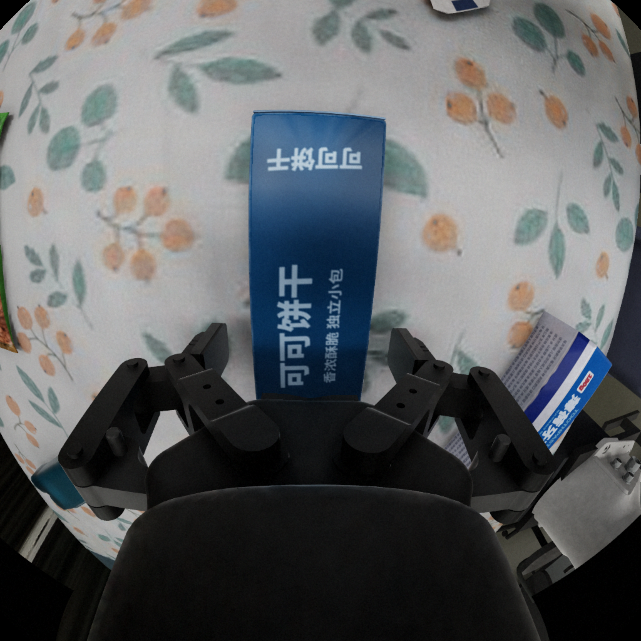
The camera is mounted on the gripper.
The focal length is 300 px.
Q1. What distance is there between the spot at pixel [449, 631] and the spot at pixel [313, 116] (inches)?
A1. 5.1 inches.

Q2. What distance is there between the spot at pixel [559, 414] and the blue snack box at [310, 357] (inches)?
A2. 6.9 inches.

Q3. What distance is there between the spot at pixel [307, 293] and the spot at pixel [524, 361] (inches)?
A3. 6.5 inches.

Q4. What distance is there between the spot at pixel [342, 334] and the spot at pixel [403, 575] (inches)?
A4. 4.1 inches.

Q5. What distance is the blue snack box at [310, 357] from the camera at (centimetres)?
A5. 12.8 centimetres.

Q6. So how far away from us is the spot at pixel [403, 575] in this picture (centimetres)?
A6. 2.1 centimetres.

